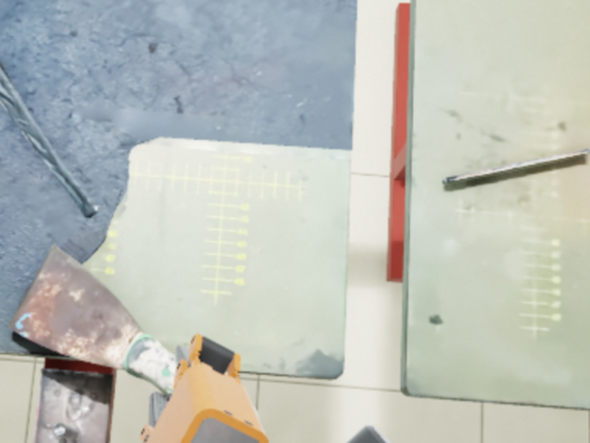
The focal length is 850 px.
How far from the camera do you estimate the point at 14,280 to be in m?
0.636

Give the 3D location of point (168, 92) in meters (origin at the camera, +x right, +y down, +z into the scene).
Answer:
(-0.103, -0.104, 0.693)

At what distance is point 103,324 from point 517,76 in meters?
0.393

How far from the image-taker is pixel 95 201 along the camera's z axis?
0.661m

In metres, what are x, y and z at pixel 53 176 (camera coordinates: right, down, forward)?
(-0.190, -0.036, 0.662)

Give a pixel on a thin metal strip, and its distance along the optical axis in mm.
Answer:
(572, 156), 709 mm

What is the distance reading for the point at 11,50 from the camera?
68.7 centimetres

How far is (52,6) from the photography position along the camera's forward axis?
702mm

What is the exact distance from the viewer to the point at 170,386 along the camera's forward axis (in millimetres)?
585

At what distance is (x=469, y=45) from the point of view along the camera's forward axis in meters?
0.736

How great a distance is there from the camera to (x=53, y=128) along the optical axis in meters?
0.673

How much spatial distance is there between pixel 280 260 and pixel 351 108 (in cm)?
14.0

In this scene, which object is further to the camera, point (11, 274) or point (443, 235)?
point (443, 235)

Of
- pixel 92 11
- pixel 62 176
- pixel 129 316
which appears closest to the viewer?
pixel 129 316

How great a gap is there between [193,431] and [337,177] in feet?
1.098

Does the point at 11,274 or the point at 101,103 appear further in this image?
the point at 101,103

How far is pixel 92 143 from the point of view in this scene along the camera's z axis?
67.4 centimetres

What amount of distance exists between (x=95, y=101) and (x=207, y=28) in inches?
4.38

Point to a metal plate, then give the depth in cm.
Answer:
(69, 403), 62.9 cm

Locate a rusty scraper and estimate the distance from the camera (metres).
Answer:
(69,327), 0.610 metres
